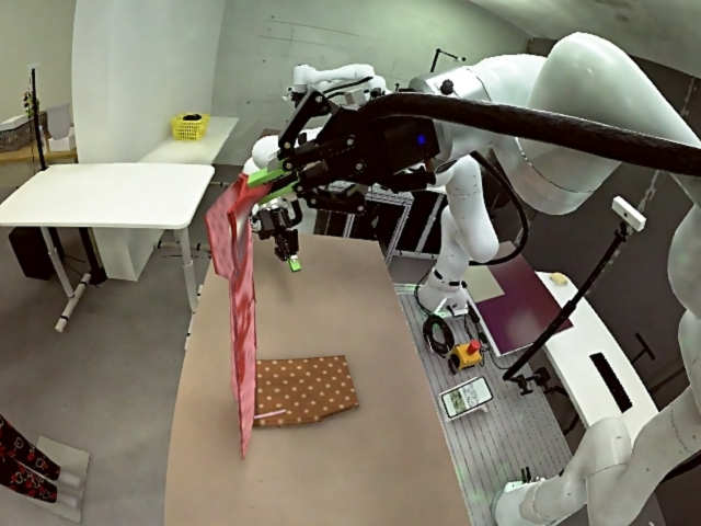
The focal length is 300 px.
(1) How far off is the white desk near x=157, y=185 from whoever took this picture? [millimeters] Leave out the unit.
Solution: 1162
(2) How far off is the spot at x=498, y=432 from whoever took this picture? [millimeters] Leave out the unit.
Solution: 753
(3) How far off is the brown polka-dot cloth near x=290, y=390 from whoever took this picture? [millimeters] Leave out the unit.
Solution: 601
